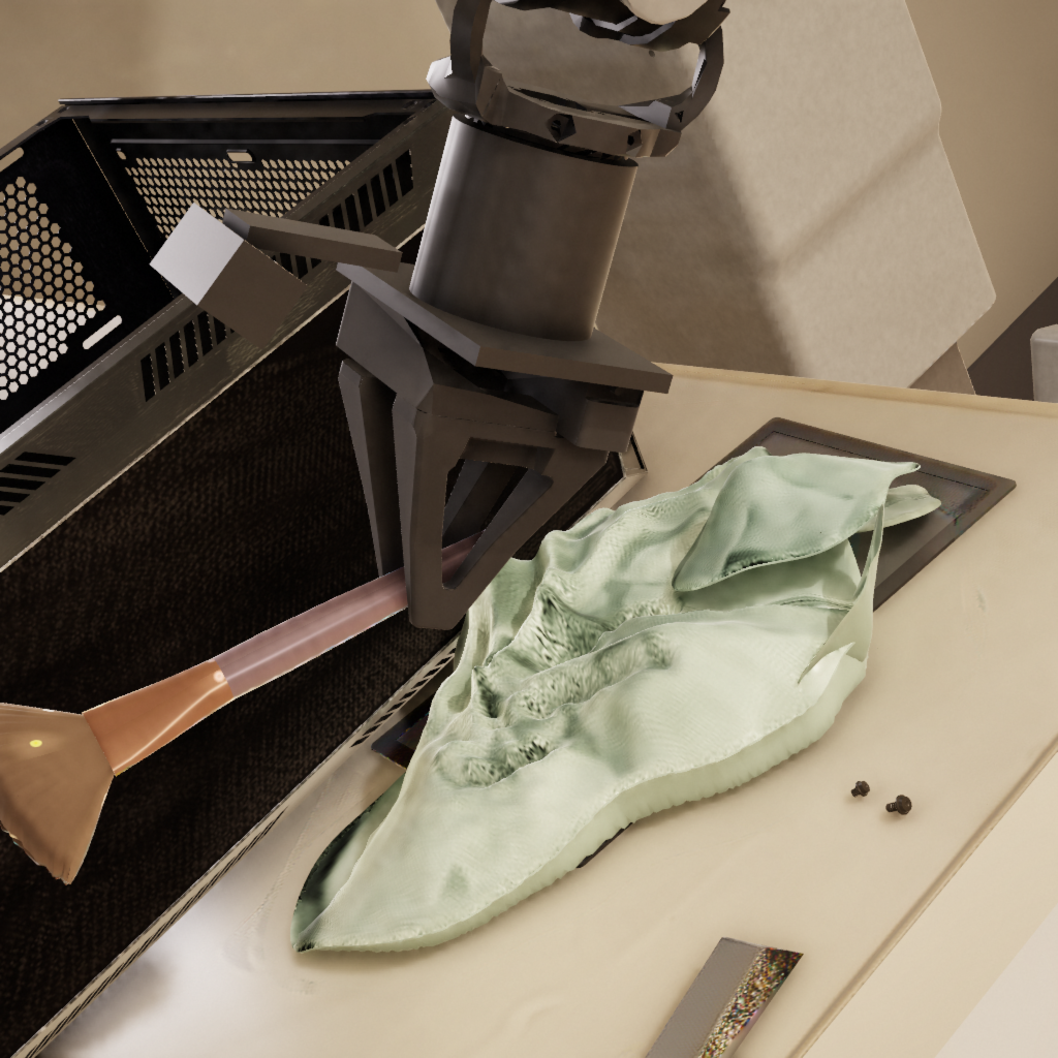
- Give an estimate of the overall length of the light green cloth. In centimetres, please. Answer in JSON.
- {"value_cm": 25.8}
- Ranking the light green cloth and the fan-shaped brush by distance from the camera, which comes out farther? Answer in JSON.
- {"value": "light green cloth"}
